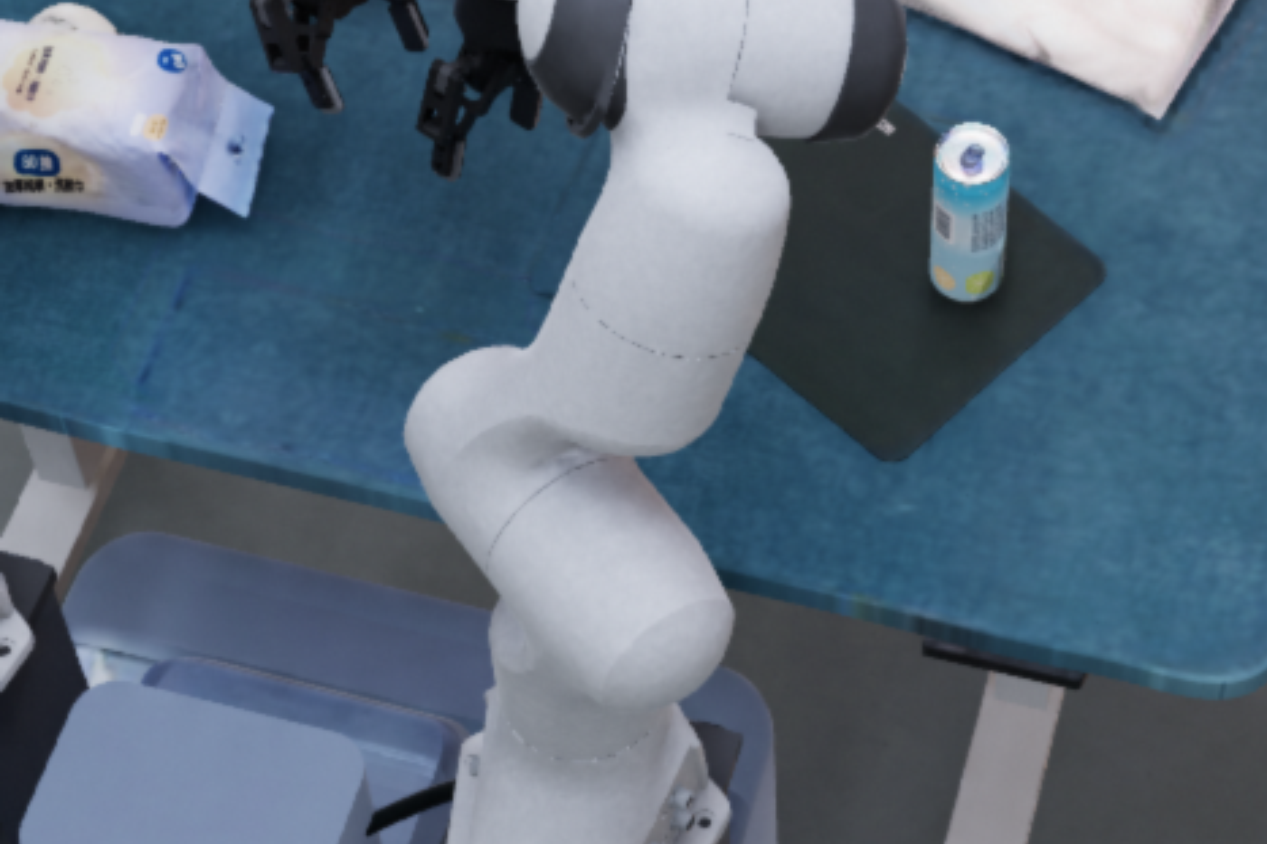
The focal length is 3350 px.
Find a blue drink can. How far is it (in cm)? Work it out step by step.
Pixel: (980, 213)
Edges: (933, 211), (1006, 214)
Size in pixels = √((1006 - 933)² + (214 - 211)²) = 73 px
Real size ≈ 5.2 cm
Depth = focal length × real size / size in pixels = 3350 × 5.2 / 73 = 238.6 cm
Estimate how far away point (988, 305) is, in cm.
249.4
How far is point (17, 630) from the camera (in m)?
2.303
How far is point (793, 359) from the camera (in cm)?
246.3
